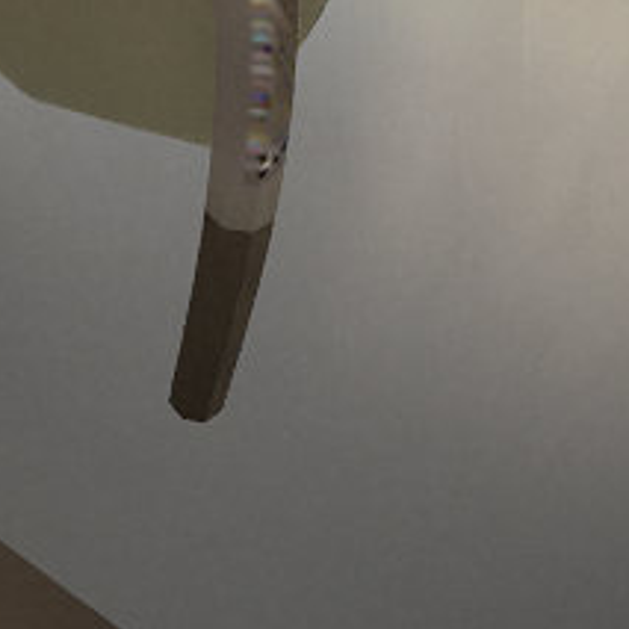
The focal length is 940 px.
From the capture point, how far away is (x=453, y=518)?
27.6 centimetres

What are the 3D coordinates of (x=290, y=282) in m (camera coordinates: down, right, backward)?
(-0.008, -0.006, -0.239)

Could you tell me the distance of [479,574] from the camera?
0.289m

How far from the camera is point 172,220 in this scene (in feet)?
0.812

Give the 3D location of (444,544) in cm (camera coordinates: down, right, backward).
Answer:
(6.7, 3.7, -28.9)

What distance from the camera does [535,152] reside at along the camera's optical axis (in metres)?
0.174

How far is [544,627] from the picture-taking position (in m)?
0.290

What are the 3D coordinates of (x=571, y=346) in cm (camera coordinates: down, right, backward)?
(0.6, 5.3, -20.5)

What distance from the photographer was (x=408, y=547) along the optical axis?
0.988 feet

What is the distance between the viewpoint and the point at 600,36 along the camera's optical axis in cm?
15.2

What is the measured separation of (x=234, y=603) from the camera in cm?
41.4

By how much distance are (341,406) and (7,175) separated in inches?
4.76

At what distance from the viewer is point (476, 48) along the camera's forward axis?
0.165m
